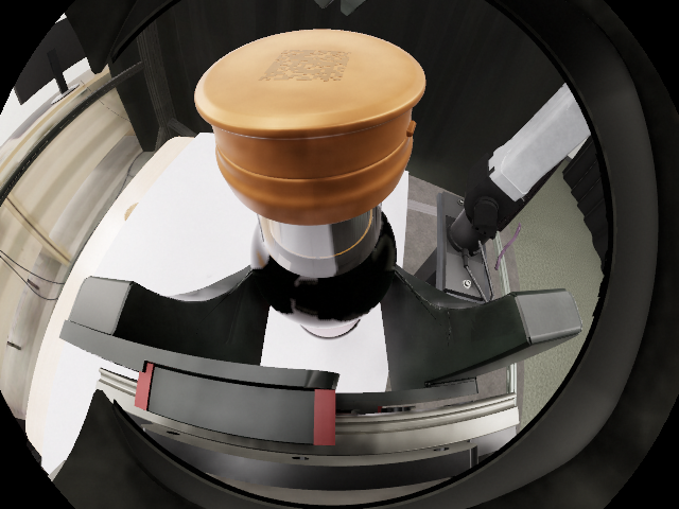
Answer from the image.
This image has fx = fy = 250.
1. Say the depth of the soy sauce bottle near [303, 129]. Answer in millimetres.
The soy sauce bottle near [303, 129] sits about 26 millimetres away.
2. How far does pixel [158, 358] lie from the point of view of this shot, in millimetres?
The camera is 29 millimetres from pixel [158, 358].
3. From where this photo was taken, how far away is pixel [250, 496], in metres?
0.010 metres or so.
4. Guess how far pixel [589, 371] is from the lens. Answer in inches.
0.4 inches from the camera.
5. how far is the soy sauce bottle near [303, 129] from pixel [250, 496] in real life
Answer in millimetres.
I'd say 34 millimetres.
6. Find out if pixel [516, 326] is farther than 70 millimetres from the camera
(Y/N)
N.
